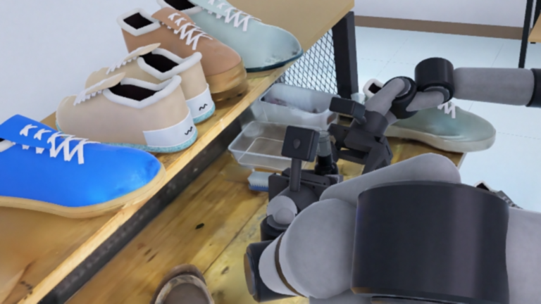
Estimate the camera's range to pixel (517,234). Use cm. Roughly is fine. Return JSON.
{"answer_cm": 29}

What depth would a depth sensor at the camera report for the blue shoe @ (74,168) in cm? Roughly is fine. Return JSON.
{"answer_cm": 62}

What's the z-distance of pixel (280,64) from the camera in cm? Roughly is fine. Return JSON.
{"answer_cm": 86}

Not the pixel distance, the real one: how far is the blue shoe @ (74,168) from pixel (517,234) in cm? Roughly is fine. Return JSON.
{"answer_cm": 49}

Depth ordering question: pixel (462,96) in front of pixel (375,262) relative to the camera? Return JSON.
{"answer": false}

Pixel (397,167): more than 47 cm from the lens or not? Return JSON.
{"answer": false}

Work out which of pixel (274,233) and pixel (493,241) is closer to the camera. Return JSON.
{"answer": "pixel (493,241)"}

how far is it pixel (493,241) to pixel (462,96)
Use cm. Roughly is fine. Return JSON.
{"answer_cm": 63}

